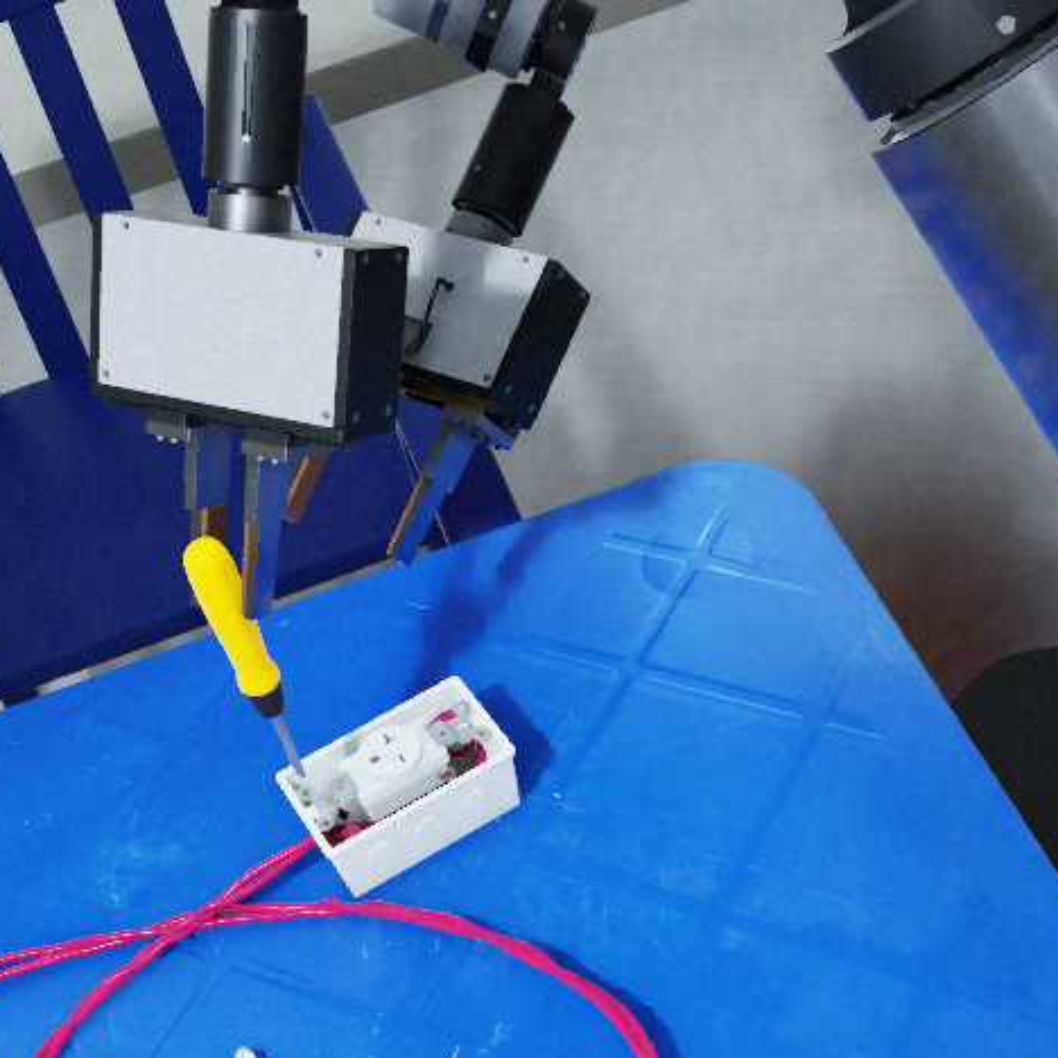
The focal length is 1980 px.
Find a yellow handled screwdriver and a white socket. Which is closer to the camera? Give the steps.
Yellow handled screwdriver: at (211, 561), depth ~ 89.8 cm
White socket: at (387, 774), depth ~ 102.2 cm
Compare the depths: 89.8 < 102.2
Closer: yellow handled screwdriver
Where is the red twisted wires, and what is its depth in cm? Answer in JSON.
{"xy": [631, 1027], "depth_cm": 92.6}
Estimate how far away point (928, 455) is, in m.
2.267
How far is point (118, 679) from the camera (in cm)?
119.0
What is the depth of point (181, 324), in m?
0.884
